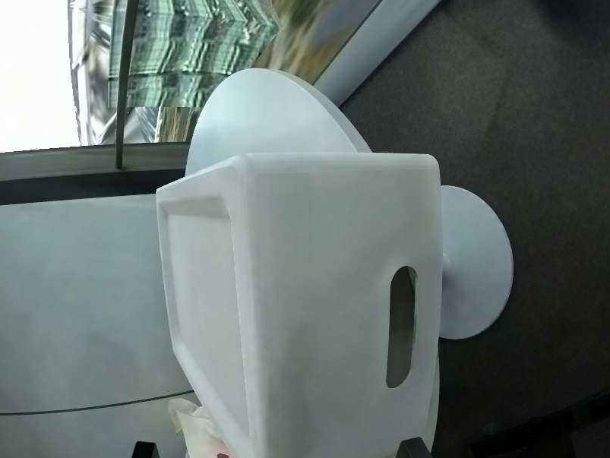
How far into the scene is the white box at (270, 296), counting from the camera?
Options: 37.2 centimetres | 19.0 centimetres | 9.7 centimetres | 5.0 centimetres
19.0 centimetres
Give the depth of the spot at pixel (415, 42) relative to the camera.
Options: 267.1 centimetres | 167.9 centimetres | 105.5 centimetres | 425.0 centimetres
105.5 centimetres
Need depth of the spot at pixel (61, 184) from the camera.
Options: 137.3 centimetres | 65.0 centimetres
137.3 centimetres
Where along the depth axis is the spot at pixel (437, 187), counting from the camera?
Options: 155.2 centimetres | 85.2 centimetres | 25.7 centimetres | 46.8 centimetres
25.7 centimetres
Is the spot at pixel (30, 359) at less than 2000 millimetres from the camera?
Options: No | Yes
Yes
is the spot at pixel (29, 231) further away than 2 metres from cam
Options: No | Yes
No
